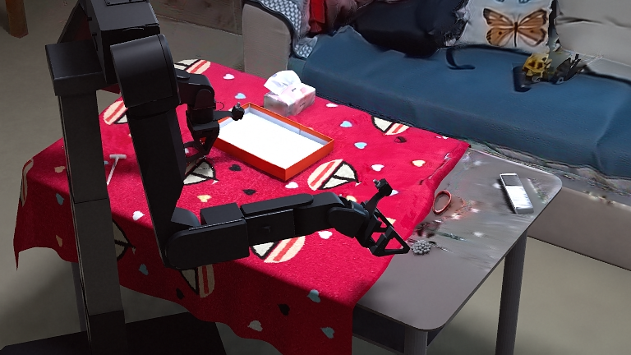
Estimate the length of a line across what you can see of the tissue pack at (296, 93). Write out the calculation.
True span ≈ 13.8 cm
Edge pixels: (265, 93), (315, 93)
Span in the image = 315 − 265 = 50 px
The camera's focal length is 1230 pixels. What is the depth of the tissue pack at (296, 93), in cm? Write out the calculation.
Depth = focal length × true span / span in the image = 1230 × 13.8 / 50 = 339.5 cm
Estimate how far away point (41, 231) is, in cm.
316.4
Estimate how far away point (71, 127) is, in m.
2.499
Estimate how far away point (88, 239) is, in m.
2.653
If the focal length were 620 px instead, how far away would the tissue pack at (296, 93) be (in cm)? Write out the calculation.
Depth = focal length × true span / span in the image = 620 × 13.8 / 50 = 171.1 cm
